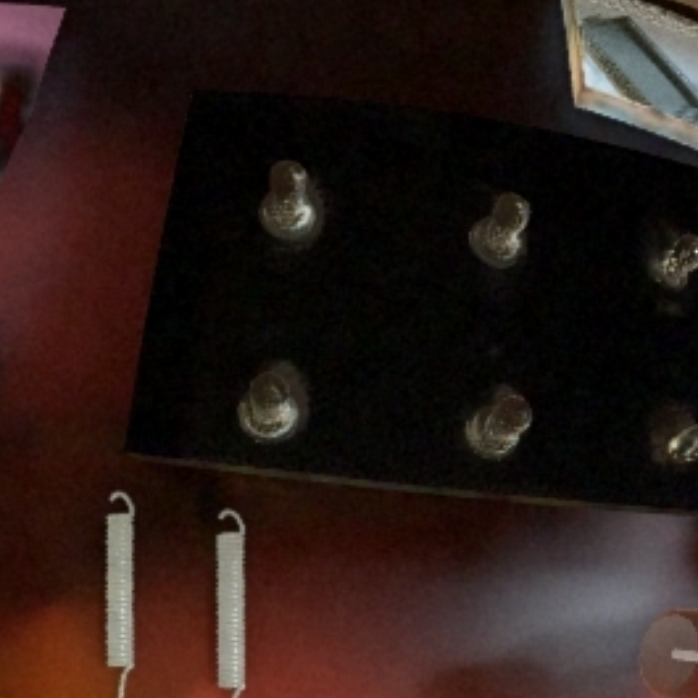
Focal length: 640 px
Prompt: Between the point at (346, 106) and the long black box at (593, 264), how far is it? Answer in m.
Response: 0.096 m

Prompt: Estimate the distance from the camera to the long black box at (593, 264). Answer in m.
Response: 0.203 m

Prompt: How far is the point at (370, 159) to the point at (183, 209)? Answer in m.
Response: 0.062 m

